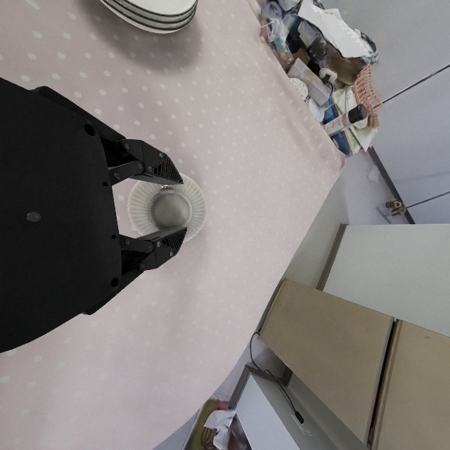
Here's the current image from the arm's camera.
**The white plate at (143, 25) — how much sideways and how much up or down to line up?**
Approximately 8.6 centimeters left and 29.8 centimeters up.

**How far forward must the end effector still travel before its fingertips draw level with the white plate at (143, 25)?**
Around 8.6 centimeters forward.

